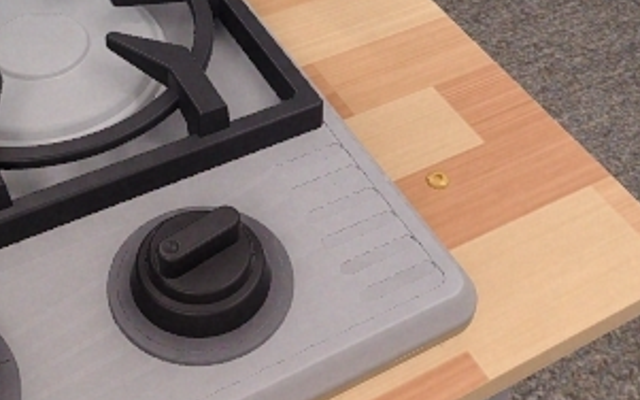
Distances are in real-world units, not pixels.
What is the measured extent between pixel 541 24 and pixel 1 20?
3.232 feet

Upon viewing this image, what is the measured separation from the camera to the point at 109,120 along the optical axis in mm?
280

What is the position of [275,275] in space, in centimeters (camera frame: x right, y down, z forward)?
(-1.2, 2.0, 24.9)

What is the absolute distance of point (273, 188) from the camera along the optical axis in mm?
271

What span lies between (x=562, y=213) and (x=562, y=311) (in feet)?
0.117

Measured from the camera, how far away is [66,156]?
10.07 inches

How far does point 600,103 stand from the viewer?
3.615ft

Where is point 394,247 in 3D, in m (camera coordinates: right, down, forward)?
(0.021, 0.013, 0.261)

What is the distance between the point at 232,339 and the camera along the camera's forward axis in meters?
0.236

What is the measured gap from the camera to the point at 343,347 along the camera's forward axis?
23.9cm

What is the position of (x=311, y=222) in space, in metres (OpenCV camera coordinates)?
(-0.003, 0.006, 0.264)

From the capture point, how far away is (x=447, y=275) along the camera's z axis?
0.255m

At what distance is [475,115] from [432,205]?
4.3cm

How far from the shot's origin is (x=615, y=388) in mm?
865

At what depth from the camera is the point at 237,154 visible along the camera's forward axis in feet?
0.904
